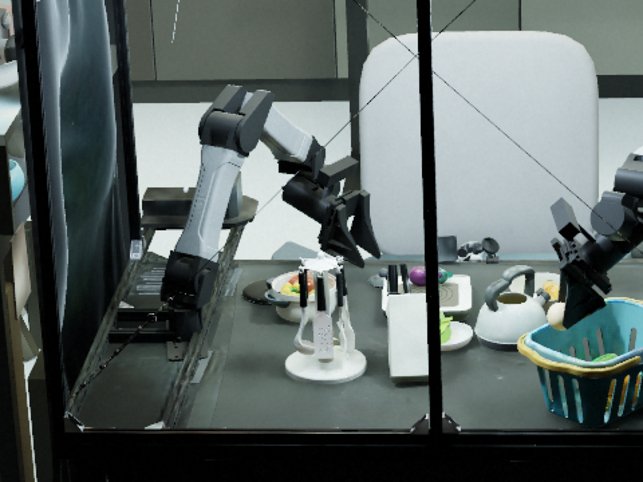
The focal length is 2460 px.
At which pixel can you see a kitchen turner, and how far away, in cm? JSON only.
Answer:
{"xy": [339, 297], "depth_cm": 409.1}

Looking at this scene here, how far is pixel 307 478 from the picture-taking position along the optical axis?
395.5cm

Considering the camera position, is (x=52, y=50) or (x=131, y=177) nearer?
(x=52, y=50)

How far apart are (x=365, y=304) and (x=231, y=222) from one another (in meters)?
0.438

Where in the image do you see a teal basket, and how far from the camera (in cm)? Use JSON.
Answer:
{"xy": [632, 313], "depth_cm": 404.6}

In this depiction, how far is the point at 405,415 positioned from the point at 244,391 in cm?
28.7

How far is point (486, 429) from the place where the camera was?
388.8 cm

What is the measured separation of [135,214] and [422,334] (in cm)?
75.2

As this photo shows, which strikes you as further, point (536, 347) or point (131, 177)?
point (131, 177)

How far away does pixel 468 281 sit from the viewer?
4.406m

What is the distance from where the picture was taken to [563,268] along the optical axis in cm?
383.2

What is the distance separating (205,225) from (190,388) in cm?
31.3

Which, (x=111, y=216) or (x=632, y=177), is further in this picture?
(x=111, y=216)

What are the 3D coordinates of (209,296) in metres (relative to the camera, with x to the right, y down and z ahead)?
(-0.194, 0.097, 4.279)

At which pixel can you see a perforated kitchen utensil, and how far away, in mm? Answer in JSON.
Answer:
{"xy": [318, 340], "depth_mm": 4108}

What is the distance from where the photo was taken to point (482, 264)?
4563mm

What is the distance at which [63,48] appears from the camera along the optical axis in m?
4.065

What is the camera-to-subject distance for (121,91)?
14.787ft

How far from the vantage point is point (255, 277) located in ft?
14.924

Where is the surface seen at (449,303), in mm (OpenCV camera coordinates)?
(224, 109, 4320)
